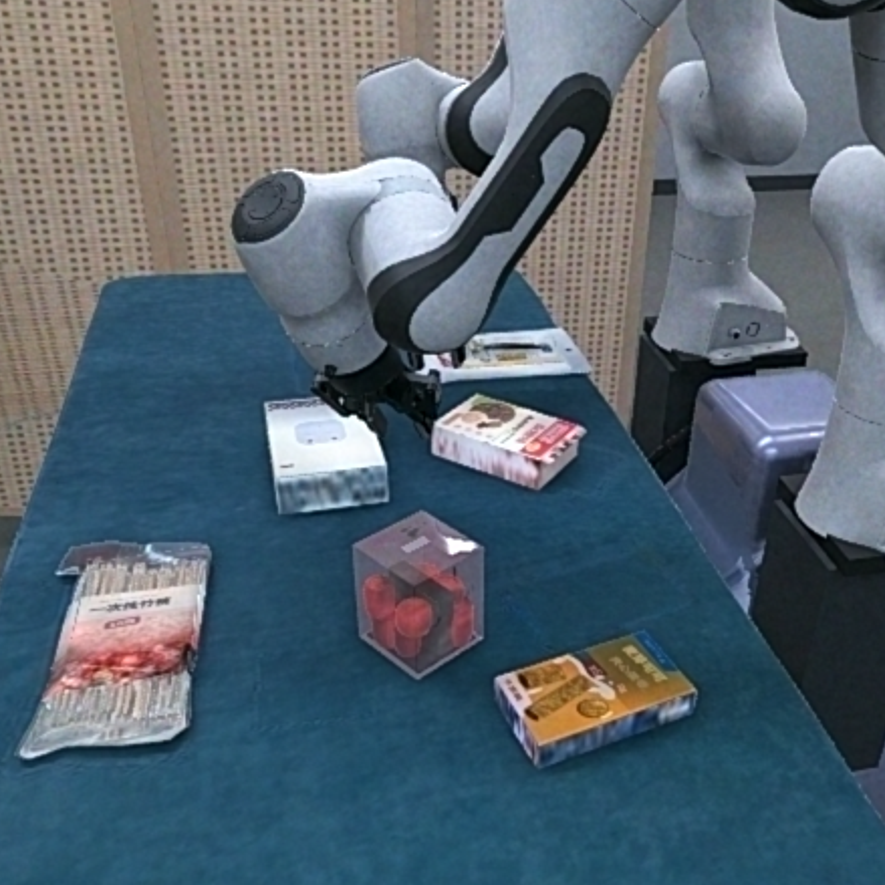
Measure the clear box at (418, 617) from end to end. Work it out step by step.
Real size ~ 15.0 cm
Edge pixels: (418, 512), (418, 678)
Apparent size = 678 - 512 = 166 px
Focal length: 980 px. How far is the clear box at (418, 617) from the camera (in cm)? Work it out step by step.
Distance = focal length * real size / apparent size = 980 * 15.0 / 166 = 88.6 cm
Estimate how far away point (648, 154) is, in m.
2.074
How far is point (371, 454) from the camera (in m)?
1.106
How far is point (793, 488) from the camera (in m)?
1.139
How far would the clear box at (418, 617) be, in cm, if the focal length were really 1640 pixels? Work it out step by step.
Distance = focal length * real size / apparent size = 1640 * 15.0 / 166 = 148.2 cm
